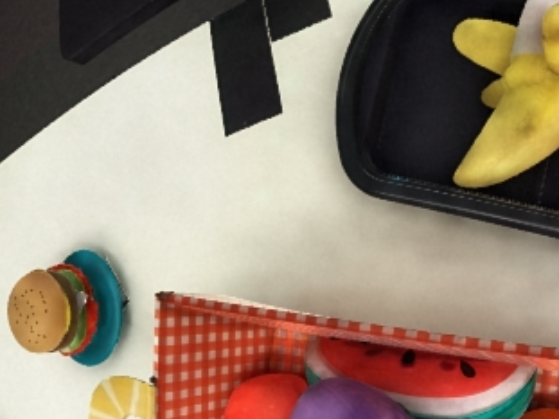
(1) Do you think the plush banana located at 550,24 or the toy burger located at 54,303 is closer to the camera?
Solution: plush banana
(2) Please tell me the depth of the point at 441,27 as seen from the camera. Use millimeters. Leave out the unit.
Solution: 326
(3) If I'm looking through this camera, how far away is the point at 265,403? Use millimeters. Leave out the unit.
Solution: 292
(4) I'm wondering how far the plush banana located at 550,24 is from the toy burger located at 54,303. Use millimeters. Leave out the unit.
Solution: 384
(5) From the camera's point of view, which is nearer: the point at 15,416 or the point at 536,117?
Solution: point at 536,117
